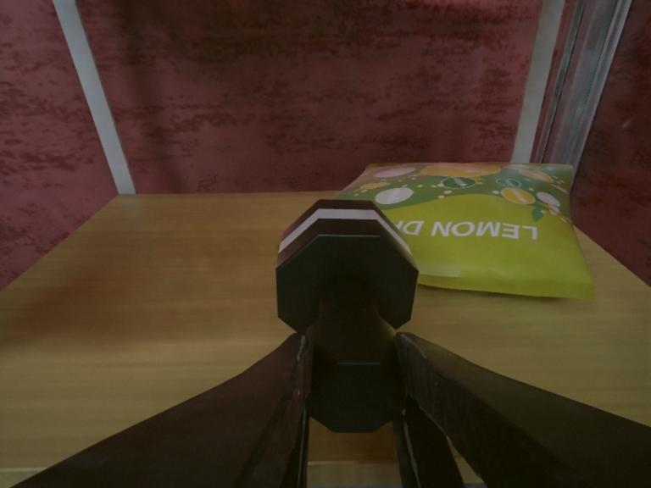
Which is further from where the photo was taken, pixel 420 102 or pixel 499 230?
pixel 420 102

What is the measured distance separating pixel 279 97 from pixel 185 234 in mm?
151

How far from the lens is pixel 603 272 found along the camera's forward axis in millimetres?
183

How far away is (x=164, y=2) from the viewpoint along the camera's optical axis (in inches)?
10.43

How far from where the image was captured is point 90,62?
0.769 feet

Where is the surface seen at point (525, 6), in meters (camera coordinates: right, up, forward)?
(0.167, 0.198, 0.320)

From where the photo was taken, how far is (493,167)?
22.3 cm

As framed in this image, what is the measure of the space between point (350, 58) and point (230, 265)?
0.209m

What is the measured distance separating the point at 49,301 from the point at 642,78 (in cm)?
42.9

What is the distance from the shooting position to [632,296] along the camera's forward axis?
16.7 centimetres

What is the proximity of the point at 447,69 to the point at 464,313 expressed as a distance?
9.94 inches

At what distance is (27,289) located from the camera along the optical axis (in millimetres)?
176

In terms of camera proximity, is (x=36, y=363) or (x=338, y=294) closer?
(x=338, y=294)

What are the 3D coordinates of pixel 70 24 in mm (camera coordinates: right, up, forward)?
(-149, 128, 224)

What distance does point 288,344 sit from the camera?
7.9cm

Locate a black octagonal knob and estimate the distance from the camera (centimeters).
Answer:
[373, 283], 10.7 centimeters

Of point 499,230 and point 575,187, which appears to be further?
point 575,187

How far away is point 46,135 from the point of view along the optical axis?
29.0 centimetres
